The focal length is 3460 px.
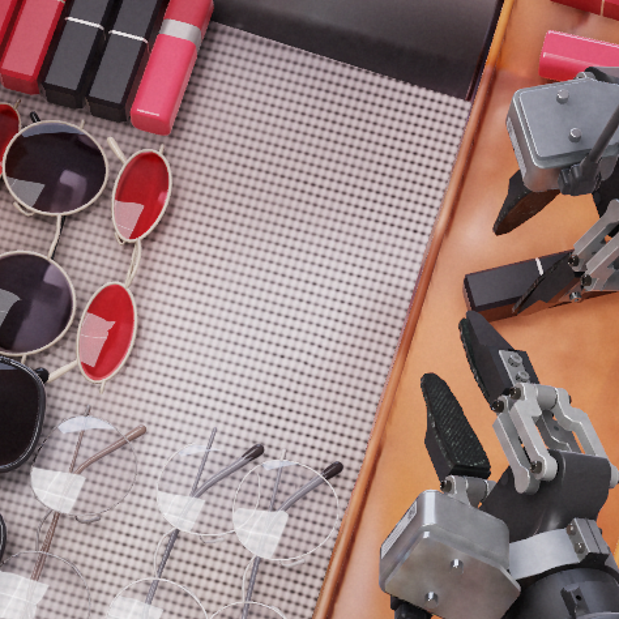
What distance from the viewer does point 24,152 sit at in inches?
67.90

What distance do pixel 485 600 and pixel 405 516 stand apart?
46 millimetres

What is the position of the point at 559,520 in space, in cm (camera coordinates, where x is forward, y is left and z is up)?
(141.6, -10.2, -8.6)

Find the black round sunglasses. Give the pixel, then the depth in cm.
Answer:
(69, 158), 172.5 cm

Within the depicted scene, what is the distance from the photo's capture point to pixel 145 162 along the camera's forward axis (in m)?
1.725

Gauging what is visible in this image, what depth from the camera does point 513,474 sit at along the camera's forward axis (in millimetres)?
1432

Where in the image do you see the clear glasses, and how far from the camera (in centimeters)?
(89,461), 165.7 centimeters

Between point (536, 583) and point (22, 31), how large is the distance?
1.581 feet

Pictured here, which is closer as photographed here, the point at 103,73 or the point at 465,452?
the point at 465,452

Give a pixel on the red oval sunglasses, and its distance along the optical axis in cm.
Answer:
(146, 187), 171.7 cm

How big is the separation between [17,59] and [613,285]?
0.337 metres

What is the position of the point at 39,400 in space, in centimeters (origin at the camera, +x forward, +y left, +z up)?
(166.4, 12.9, -4.3)

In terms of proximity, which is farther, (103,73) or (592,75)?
(103,73)

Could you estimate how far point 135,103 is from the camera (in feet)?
5.656

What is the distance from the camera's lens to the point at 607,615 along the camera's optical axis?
1374mm

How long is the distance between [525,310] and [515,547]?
26.1 cm

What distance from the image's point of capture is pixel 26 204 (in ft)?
5.622

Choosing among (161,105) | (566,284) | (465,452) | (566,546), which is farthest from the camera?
(161,105)

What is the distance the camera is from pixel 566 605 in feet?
4.560

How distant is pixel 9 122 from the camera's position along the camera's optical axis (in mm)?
1736
